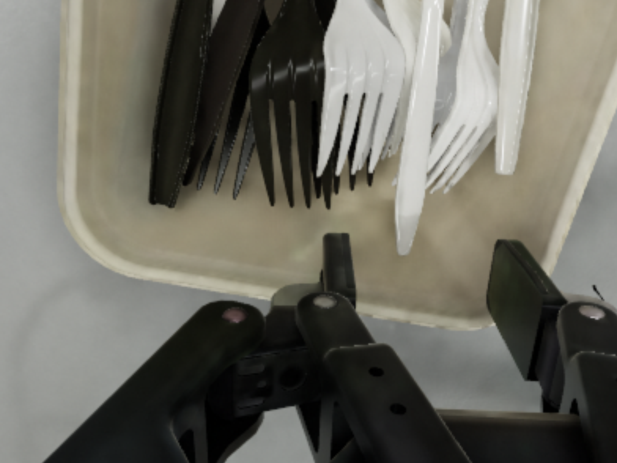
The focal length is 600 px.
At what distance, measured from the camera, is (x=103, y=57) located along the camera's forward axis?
167mm

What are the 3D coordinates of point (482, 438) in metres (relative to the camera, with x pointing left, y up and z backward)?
(-0.027, -0.032, -0.092)

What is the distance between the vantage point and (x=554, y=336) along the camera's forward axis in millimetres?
128

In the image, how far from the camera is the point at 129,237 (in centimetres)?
18.9

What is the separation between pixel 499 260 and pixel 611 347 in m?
0.053

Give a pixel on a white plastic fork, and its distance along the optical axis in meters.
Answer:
(361, 59), 0.171 meters

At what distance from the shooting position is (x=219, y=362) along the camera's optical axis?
10.7 cm

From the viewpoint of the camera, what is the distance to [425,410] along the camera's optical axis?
8.8 centimetres

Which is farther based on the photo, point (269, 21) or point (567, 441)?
point (269, 21)

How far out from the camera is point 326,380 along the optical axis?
10.3 centimetres

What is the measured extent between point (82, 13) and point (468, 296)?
14.2 cm

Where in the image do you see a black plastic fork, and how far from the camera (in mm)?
[277, 76], 180 mm

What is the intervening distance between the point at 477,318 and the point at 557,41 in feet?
0.286

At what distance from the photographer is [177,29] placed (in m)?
0.180

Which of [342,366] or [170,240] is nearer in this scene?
[342,366]

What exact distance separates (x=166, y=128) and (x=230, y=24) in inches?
1.54

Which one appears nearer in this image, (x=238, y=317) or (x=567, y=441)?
(x=567, y=441)

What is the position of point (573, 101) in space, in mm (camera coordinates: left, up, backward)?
(-76, 37, -172)

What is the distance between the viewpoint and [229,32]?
179 mm
